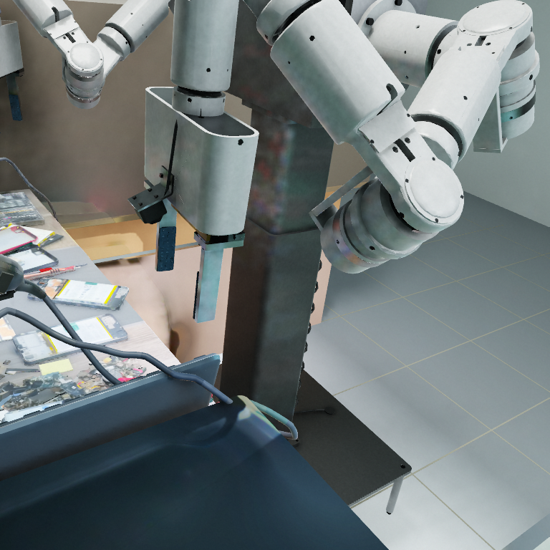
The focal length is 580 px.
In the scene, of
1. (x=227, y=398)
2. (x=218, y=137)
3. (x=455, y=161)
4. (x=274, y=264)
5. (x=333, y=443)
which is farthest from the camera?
(x=333, y=443)

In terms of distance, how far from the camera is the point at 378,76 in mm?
455

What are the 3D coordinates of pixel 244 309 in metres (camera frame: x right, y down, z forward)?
(-0.064, 0.073, 1.220)

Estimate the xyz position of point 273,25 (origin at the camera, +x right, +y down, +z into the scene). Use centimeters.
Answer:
(-0.1, -20.0, 46.6)

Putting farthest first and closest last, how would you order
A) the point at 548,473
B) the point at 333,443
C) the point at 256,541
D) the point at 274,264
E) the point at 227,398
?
the point at 548,473 → the point at 333,443 → the point at 274,264 → the point at 227,398 → the point at 256,541

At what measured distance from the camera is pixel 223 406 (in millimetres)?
630

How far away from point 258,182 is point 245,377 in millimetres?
435

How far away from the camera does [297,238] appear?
1.13 meters

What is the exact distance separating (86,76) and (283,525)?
2.870ft

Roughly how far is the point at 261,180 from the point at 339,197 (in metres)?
0.56

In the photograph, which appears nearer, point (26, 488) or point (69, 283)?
point (26, 488)

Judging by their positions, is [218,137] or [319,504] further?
[319,504]

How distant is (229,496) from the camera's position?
52.5 centimetres

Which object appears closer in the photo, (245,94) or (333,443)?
(245,94)

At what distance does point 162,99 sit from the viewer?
528 mm

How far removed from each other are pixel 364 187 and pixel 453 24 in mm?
377

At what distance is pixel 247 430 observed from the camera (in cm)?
60.2

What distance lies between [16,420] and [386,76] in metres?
0.43

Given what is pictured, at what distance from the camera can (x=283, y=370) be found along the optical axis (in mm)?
1288

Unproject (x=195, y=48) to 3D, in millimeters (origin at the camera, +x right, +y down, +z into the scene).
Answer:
(-64, -183, 469)

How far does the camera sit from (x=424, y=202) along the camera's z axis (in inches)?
18.49

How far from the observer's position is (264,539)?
490 mm

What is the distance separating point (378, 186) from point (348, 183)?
0.04 m
